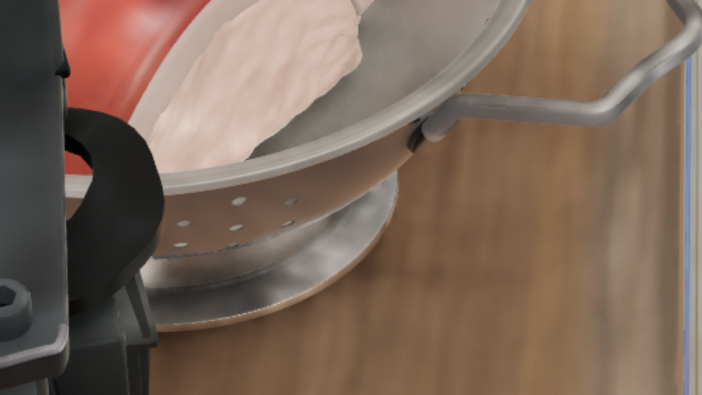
**Question:** Next, the distance between the spot at (582, 188) and the spot at (251, 301). I need it in inches.
**Answer:** 1.9

**Question:** The spot at (93, 365) further away than the spot at (131, 62)?
**Answer:** nope

**Question:** Report the depth difference of the spot at (251, 301) with respect to the spot at (110, 142). I need it in inches.
**Answer:** 4.3

**Question:** What's the range from the camera to the spot at (13, 157) (inches)?
**Answer:** 14.6

**Question:** depth from camera for the spot at (232, 152)
I need it in inches.
**Answer:** 19.4

